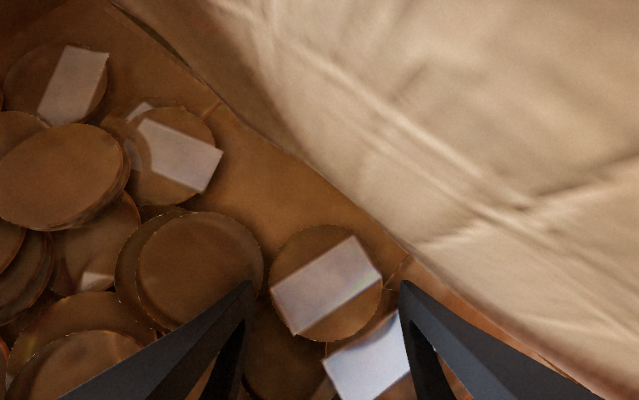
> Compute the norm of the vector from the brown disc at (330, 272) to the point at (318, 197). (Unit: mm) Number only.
37
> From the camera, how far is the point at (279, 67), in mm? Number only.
61
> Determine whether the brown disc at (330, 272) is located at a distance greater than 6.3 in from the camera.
No
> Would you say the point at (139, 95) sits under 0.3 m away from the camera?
Yes
